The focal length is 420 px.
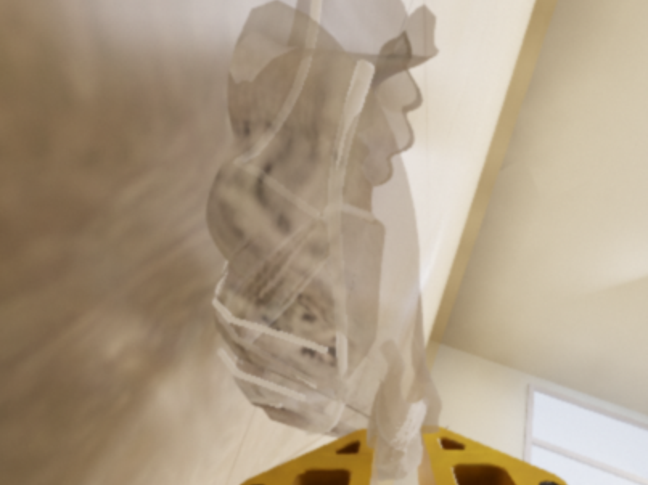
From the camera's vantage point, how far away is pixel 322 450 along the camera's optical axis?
0.089 m

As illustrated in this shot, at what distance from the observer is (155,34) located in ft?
0.309

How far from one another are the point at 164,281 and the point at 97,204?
0.029 m

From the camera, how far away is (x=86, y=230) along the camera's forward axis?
9.0 cm

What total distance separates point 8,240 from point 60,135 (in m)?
0.019

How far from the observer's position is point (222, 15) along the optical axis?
0.110 meters

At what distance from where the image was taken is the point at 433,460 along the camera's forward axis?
0.261 feet

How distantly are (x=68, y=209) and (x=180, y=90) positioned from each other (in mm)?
36

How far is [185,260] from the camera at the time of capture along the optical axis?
120 millimetres

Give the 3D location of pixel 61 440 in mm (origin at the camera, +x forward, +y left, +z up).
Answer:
(97, 56, -45)

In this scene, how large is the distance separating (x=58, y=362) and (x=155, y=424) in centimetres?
4.6

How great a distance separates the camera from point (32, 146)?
78mm

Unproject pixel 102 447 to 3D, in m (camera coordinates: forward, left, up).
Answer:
(0.108, 0.054, -0.053)

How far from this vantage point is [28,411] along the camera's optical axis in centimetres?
8.8

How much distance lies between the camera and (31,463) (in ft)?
0.299

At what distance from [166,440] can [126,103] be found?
9.9cm

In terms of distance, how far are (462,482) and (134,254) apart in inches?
3.49

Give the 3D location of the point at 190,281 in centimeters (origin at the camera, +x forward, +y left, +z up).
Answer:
(12.4, 3.5, -1.3)
